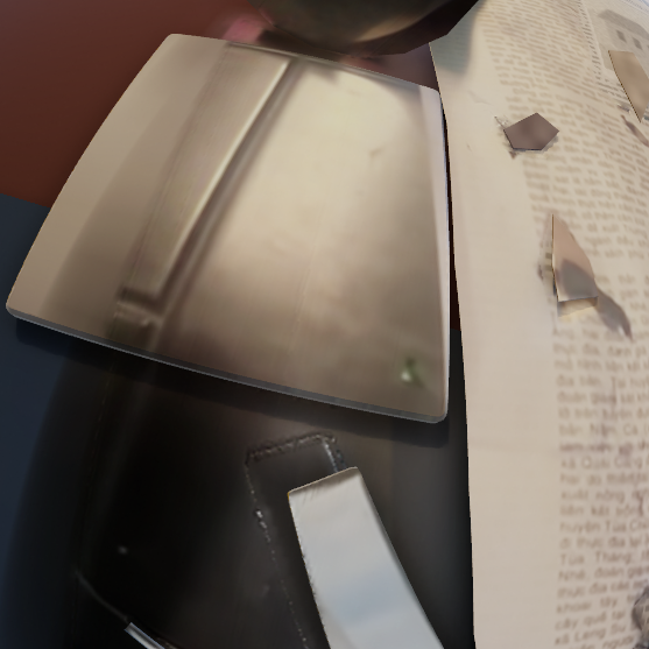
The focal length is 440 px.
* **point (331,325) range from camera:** 9cm.
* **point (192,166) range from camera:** 10cm.
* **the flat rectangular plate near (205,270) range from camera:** 9cm.
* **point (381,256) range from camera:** 10cm.
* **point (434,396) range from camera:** 9cm.
